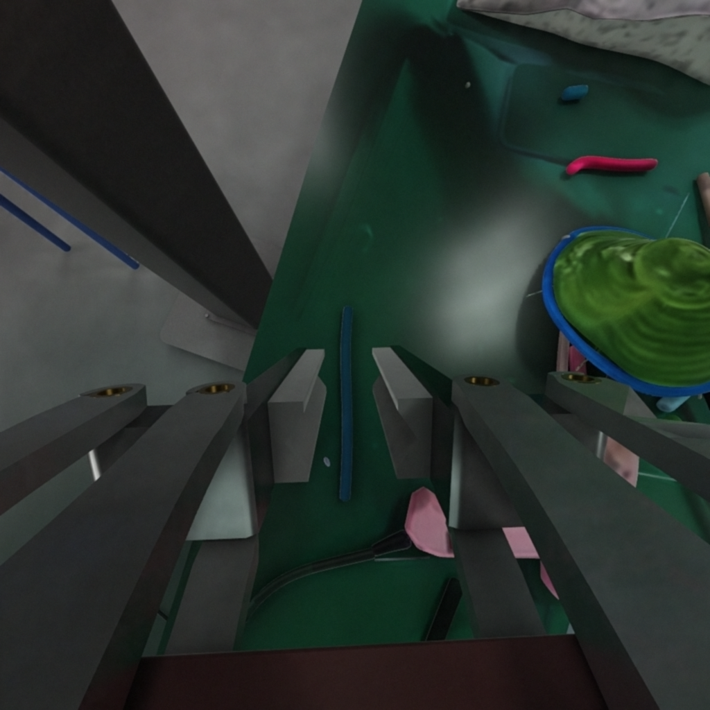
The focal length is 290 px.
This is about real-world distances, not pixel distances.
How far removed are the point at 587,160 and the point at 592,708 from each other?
29.0 cm

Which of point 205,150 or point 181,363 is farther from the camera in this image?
point 205,150

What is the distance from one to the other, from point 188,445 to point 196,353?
0.97 metres

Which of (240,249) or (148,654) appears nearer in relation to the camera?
(240,249)

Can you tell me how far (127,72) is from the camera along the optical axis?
0.30 metres

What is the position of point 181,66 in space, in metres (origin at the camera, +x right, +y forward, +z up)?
(-0.677, 1.117, 1.122)

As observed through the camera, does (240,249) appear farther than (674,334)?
Yes

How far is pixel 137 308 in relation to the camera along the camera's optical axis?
0.94m

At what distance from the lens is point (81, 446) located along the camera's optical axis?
37 mm

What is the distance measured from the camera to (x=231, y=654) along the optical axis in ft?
0.06

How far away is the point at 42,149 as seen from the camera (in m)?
0.26

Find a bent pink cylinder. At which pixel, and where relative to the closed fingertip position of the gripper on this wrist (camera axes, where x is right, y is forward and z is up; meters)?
[576,166], offset (0.159, 0.081, 0.140)

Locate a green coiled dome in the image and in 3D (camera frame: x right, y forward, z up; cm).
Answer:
(633, 289), at (15.0, 15.4, 3.5)

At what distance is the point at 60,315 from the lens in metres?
0.93

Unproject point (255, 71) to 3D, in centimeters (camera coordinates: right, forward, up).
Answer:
(-39.0, 112.2, 110.9)

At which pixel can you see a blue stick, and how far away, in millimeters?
(346, 423), 170 millimeters

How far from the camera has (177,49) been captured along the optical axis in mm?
1131

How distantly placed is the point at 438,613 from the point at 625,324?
0.18 meters

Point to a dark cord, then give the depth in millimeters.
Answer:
(295, 575), 154 millimeters

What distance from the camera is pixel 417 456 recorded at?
6.4 cm

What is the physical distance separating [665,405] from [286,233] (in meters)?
1.04

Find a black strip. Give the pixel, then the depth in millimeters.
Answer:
(438, 629), 151 millimeters
